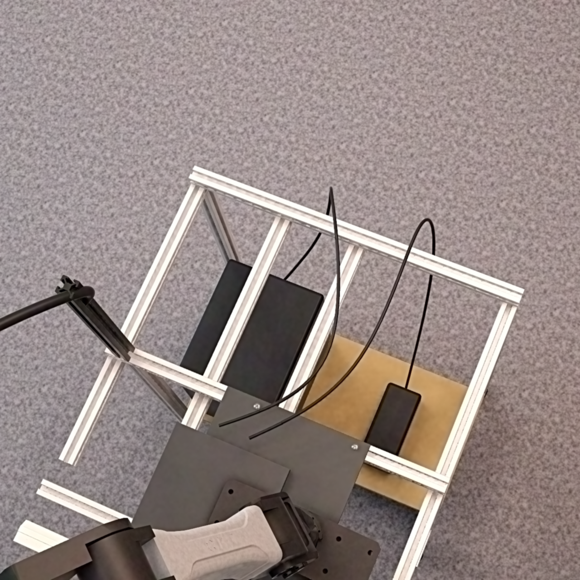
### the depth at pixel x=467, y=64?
2.25 m

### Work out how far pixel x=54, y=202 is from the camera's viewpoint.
2.23 m

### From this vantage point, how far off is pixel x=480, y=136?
2.20 m

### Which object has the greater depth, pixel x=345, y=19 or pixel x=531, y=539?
pixel x=345, y=19

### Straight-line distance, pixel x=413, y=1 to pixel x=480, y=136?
0.32 m

